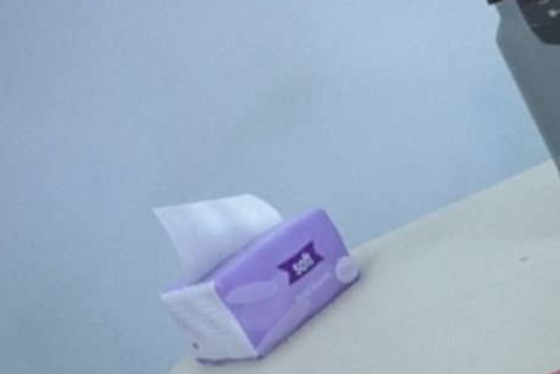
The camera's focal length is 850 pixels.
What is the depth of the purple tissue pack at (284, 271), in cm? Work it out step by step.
Physical size: about 14.6 cm
Endpoints: (162, 291), (354, 261)
Size in the image = sqrt((354 - 162)^2 + (291 - 261)^2) = 194 px
Distance = focal length * physical size / size in the image = 850 * 14.6 / 194 = 64.0 cm
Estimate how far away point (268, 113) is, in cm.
102.2
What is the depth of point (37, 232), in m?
1.338
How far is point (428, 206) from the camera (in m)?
0.973
